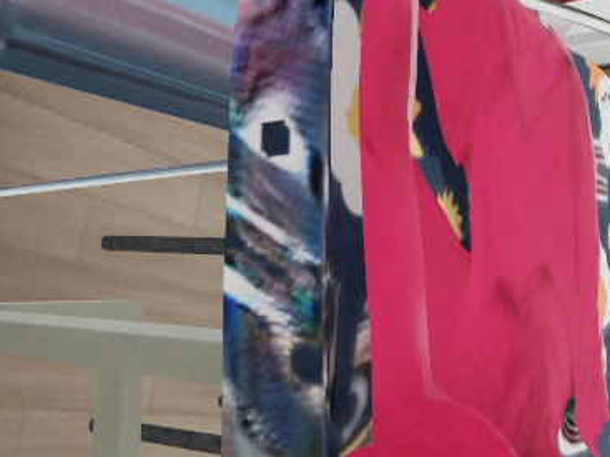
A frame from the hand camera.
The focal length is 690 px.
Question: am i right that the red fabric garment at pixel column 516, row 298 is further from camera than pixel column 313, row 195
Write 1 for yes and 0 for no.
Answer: 1

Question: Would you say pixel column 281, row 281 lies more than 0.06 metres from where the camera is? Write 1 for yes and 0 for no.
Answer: 1

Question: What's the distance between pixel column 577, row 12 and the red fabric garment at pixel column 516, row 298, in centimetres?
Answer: ~10.2 centimetres

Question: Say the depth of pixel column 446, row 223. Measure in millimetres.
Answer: ~150 millimetres

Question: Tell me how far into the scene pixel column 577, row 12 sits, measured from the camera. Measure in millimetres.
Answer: ~219 millimetres

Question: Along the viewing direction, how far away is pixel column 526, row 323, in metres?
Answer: ~0.184 metres

